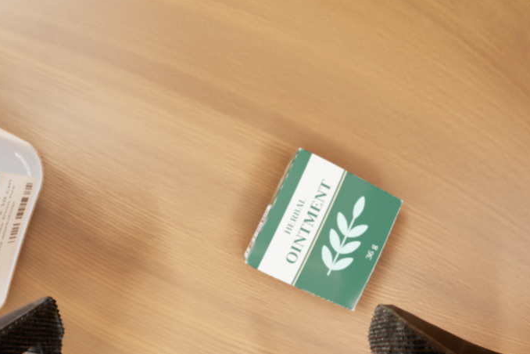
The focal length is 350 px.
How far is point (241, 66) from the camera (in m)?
0.202
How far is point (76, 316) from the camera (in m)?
0.183
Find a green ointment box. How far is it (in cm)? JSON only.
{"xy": [324, 247], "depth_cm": 16.8}
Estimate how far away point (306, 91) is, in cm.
20.0
